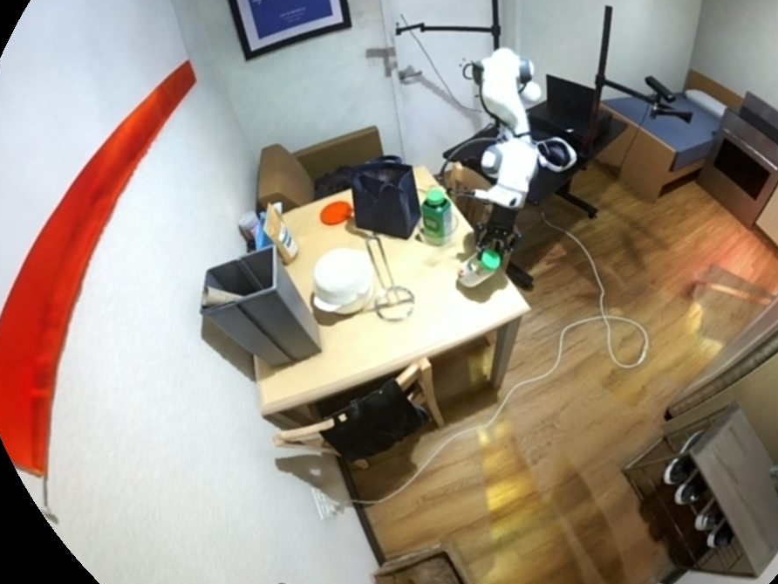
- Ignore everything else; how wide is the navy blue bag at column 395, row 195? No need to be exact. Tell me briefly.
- Something like 25 centimeters.
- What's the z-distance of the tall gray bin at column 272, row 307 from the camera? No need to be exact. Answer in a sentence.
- That's 71 centimeters.
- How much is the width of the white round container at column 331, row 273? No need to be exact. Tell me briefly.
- Best guess: 19 centimeters.
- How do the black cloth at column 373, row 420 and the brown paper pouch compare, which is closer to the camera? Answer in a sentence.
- The black cloth is closer to the camera.
